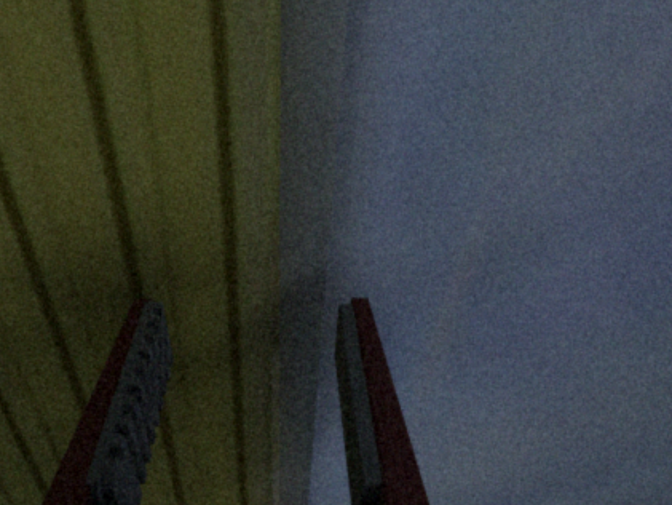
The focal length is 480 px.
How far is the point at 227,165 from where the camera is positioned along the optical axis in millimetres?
104

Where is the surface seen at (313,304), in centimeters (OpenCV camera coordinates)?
(-0.8, 1.4, 14.0)

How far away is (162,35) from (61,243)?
5.9 cm

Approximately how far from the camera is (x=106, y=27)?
0.083 meters

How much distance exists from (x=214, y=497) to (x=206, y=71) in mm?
170

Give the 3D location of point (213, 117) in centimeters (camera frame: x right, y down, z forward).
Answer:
(-2.7, -2.9, 9.7)

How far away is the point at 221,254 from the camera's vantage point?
0.120 metres

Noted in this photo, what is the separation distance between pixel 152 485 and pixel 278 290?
110 mm

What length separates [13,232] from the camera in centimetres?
10.9

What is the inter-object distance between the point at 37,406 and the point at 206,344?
0.212 ft

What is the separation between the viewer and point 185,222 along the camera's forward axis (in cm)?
11.3

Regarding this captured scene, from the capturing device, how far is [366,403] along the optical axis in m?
0.093

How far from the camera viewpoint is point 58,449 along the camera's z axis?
16.7cm

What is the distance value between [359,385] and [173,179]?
5.9 cm

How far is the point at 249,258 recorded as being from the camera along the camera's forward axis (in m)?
0.121

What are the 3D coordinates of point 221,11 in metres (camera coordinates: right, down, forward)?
(-0.022, -0.045, 0.084)

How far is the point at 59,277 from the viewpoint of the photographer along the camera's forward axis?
119mm
